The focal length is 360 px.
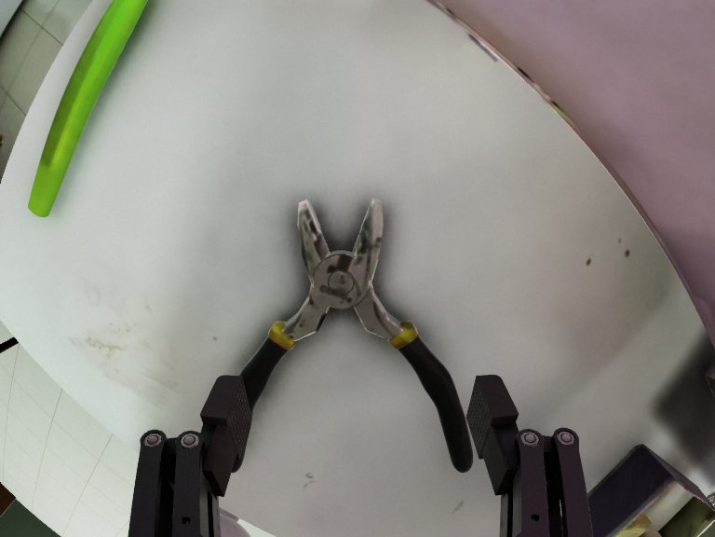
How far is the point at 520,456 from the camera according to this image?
7.1cm

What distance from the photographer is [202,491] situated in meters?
0.065

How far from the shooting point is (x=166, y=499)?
0.233ft

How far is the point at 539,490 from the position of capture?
0.061 meters

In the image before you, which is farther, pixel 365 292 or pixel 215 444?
pixel 365 292

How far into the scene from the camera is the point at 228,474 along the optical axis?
8.1cm

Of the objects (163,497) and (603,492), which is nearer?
(163,497)

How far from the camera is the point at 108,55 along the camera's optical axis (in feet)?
0.388

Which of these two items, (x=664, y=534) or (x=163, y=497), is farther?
(x=664, y=534)

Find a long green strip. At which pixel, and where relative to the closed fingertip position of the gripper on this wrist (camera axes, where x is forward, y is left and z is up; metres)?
(87, 68), offset (0.014, 0.125, 0.134)

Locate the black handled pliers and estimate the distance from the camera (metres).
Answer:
(342,279), 0.146 metres

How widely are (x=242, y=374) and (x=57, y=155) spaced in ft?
0.470

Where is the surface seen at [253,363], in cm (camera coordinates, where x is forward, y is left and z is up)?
(15.6, 4.7, -4.3)

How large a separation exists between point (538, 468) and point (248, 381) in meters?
0.130

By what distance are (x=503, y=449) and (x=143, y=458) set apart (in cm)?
8.8

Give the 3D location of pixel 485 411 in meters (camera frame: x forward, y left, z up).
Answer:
(0.090, -0.035, -0.039)

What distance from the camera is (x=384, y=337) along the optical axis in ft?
0.502

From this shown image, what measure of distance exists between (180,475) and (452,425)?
137 mm

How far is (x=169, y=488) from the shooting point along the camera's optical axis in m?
0.070
